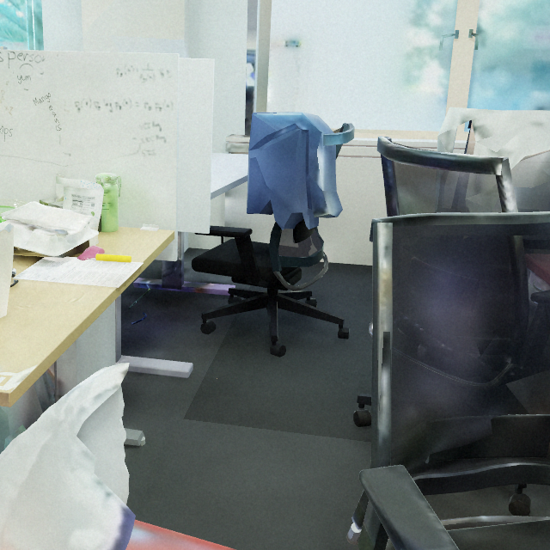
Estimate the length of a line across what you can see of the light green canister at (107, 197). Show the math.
True size: about 18.2 cm
Edge pixels: (107, 172), (107, 231)
Apparent size = 231 - 172 = 59 px
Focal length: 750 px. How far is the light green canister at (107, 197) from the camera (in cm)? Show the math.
Depth = focal length * true size / apparent size = 750 * 18.2 / 59 = 231.4 cm
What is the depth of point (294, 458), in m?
2.491
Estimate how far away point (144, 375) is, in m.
3.084
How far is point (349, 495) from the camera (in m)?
2.295
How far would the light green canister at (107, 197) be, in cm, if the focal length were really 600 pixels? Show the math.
Depth = focal length * true size / apparent size = 600 * 18.2 / 59 = 185.1 cm
